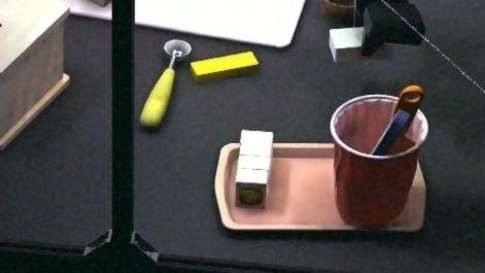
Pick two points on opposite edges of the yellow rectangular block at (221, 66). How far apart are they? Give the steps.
Actual span ≈ 7.6 cm
Edges: (191, 72), (256, 60)
Span in the image = √((256 - 191)² + (72 - 60)²) = 66 px
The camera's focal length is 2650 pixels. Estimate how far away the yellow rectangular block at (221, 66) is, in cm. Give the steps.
Distance = focal length × actual span / span in the image = 2650 × 7.6 / 66 = 305.2 cm
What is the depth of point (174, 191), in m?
2.88
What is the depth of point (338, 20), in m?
3.13
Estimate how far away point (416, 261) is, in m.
2.81
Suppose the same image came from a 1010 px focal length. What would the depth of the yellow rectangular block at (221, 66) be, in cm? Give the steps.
Distance = focal length × actual span / span in the image = 1010 × 7.6 / 66 = 116.3 cm
